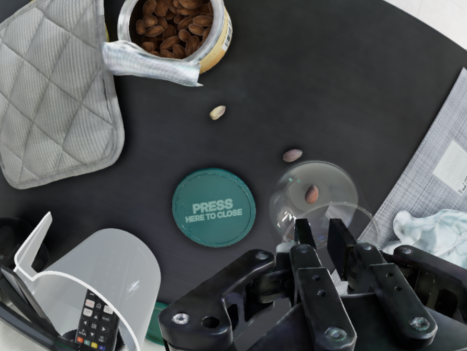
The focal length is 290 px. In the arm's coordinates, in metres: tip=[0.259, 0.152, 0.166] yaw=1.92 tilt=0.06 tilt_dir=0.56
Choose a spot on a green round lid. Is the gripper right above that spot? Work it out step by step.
Green round lid: pixel (210, 195)
Where the gripper would land: (296, 178)
Error right in the image: about -0.084 m
Error up in the image: about -0.018 m
Image right, in the arm's axes = (cos(yaw), sin(yaw)) = (cos(1.92), sin(1.92)) = (-0.342, 0.940)
Image up, in the arm's axes = (-sin(yaw), cos(yaw)) = (-0.940, -0.342)
Move = error right * image right + error up * image up = -0.084 * (-0.342, 0.940) + (-0.018) * (-0.940, -0.342) = (0.046, -0.073) m
Goal = tip + move = (0.259, 0.152) + (0.046, -0.073) = (0.305, 0.079) m
Distance to move = sqrt(0.046^2 + (-0.073)^2) = 0.086 m
Lined up (within 0.02 m)? 0.086 >= 0.02, so no
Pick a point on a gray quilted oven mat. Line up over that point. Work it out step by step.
Gray quilted oven mat: pixel (44, 117)
Where the gripper would land: (296, 178)
Error right in the image: about -0.267 m
Error up in the image: about 0.075 m
Image right, in the arm's axes = (cos(yaw), sin(yaw)) = (cos(1.92), sin(1.92)) = (-0.342, 0.940)
Image up, in the arm's axes = (-sin(yaw), cos(yaw)) = (-0.940, -0.342)
Move = error right * image right + error up * image up = -0.267 * (-0.342, 0.940) + 0.075 * (-0.940, -0.342) = (0.021, -0.277) m
Goal = tip + move = (0.259, 0.152) + (0.021, -0.277) = (0.280, -0.125) m
Distance to move = sqrt(0.021^2 + (-0.277)^2) = 0.278 m
Lined up before moving (within 0.02 m)? 0.278 >= 0.02, so no
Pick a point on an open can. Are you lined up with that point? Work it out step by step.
Open can: pixel (187, 73)
Where the gripper would land: (296, 178)
Error right in the image: about -0.085 m
Error up in the image: about 0.097 m
Image right, in the arm's axes = (cos(yaw), sin(yaw)) = (cos(1.92), sin(1.92)) = (-0.342, 0.940)
Image up, in the arm's axes = (-sin(yaw), cos(yaw)) = (-0.940, -0.342)
Move = error right * image right + error up * image up = -0.085 * (-0.342, 0.940) + 0.097 * (-0.940, -0.342) = (-0.062, -0.113) m
Goal = tip + move = (0.259, 0.152) + (-0.062, -0.113) = (0.197, 0.039) m
Distance to move = sqrt((-0.062)^2 + (-0.113)^2) = 0.129 m
Lined up (within 0.02 m)? 0.129 >= 0.02, so no
